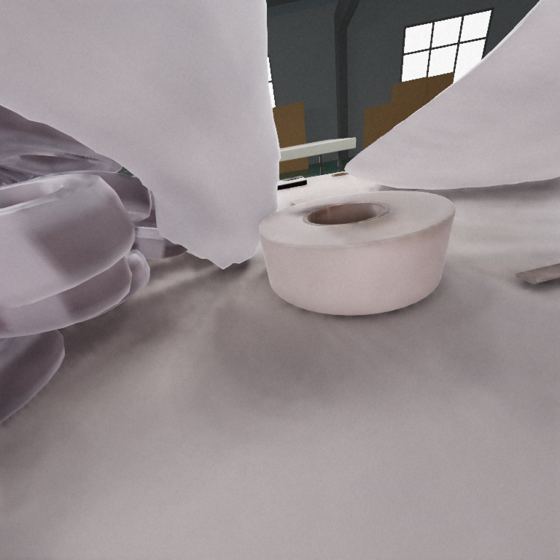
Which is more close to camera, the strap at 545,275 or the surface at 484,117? strap at 545,275
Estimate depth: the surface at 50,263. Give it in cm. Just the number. 7.9
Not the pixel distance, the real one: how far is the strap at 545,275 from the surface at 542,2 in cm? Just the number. 16.7
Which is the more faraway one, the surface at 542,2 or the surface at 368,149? surface at 368,149
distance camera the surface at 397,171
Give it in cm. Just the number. 28.7
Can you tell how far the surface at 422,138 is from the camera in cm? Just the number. 22.7
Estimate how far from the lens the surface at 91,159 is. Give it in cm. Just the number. 18.7
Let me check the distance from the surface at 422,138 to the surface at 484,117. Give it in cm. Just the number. 4.7
